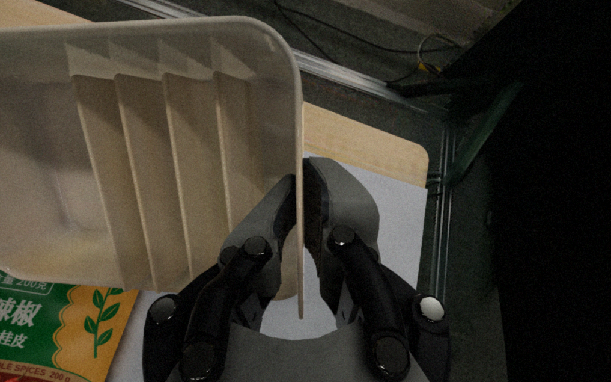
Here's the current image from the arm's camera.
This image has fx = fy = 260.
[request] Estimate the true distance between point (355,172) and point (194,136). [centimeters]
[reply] 27.5 centimeters
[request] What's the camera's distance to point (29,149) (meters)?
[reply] 0.197 meters
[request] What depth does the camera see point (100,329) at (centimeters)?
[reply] 26.3 centimeters
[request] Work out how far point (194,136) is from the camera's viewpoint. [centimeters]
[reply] 14.5 centimeters
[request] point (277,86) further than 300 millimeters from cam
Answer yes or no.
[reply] no
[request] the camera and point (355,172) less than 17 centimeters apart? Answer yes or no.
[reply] no
